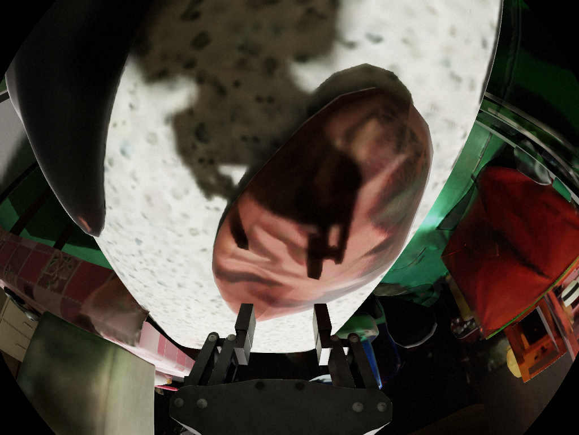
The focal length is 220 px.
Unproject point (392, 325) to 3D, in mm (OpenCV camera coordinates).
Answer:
(872, 915, 1572)

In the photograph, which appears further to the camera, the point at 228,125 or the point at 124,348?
the point at 124,348

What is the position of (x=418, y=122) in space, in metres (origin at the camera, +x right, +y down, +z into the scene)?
(0.061, -0.045, 0.085)

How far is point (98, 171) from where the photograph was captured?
100 millimetres

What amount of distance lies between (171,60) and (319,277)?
0.501 ft

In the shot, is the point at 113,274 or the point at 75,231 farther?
the point at 75,231

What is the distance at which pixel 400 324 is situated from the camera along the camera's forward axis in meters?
1.53

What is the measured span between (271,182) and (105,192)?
13.3cm

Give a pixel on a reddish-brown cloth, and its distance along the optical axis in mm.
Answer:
[290, 213], 111 mm

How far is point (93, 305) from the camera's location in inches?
8.49

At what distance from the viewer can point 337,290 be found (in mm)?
166

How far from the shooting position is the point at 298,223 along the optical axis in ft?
0.37

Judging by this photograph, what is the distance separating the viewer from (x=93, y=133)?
0.249 feet

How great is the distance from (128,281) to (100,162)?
17.1 centimetres

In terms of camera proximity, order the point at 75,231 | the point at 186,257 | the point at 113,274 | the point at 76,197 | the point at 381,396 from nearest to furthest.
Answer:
the point at 381,396 → the point at 76,197 → the point at 186,257 → the point at 113,274 → the point at 75,231

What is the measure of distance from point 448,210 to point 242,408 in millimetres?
1531

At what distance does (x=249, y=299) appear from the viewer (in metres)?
0.18

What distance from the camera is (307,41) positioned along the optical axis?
3.18 inches
